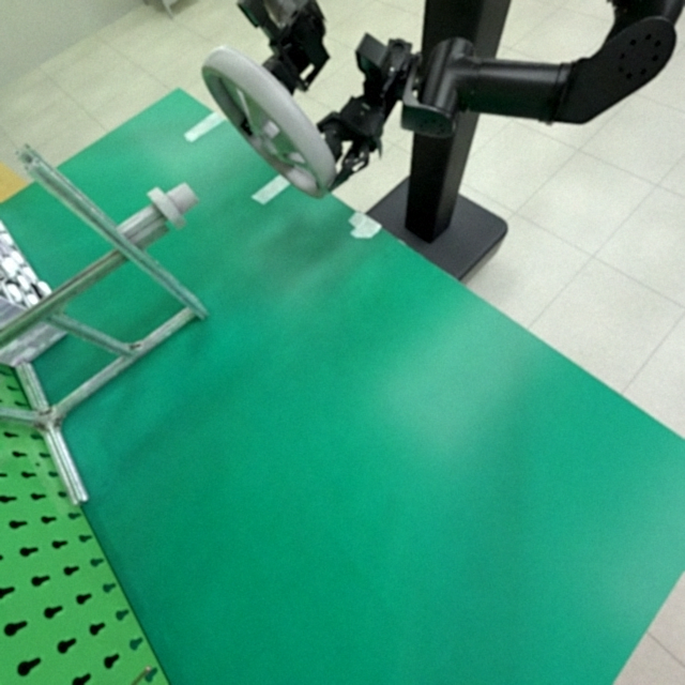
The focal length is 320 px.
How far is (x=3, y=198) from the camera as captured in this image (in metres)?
1.255

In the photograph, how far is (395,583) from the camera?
517 millimetres

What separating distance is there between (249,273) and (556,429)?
28.72 inches

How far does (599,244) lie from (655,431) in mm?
1454

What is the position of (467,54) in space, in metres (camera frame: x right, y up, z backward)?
(0.207, 0.479, -0.526)

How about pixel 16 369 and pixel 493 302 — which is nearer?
pixel 16 369

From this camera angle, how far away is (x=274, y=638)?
51.0 cm

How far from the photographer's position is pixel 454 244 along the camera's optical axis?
55.23 inches

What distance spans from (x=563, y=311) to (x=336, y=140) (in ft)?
4.643

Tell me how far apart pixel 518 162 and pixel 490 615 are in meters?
2.185

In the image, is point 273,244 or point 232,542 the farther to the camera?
point 273,244

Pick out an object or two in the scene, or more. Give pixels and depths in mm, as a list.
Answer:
- stand (49, 417): 680 mm
- gray wheel (276, 120): 485 mm

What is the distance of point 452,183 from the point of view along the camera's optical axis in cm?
116.3

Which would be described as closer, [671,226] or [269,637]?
[269,637]

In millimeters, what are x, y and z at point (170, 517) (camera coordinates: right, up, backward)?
(-323, -329, -596)

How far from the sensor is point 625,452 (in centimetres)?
54.8

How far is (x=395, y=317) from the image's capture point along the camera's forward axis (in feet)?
2.276

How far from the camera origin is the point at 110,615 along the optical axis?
0.512m
